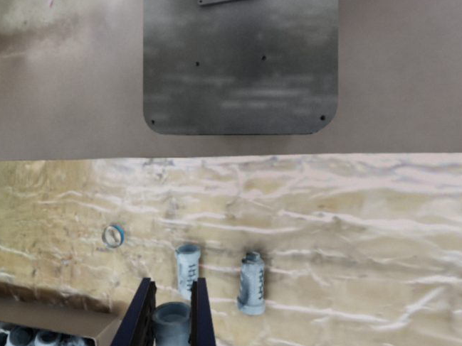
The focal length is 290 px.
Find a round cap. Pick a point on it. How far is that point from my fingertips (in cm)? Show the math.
Where the fingertips would meet: at (174, 307), depth ~ 13.1 cm
Round cap: at (109, 233), depth ~ 22.7 cm
Forward = object depth - fingertip depth = 22.7 - 13.1 = 9.6 cm
Right of the fingertips ~ -5.8 cm
Down from the fingertips ~ -0.3 cm
Straight-line distance = sqrt(forward**2 + right**2 + down**2) = sqrt(9.6**2 + (-5.8)**2 + (-0.3)**2) = 11.2 cm
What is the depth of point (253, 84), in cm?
73.8
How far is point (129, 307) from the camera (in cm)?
10.8
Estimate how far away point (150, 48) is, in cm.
83.9
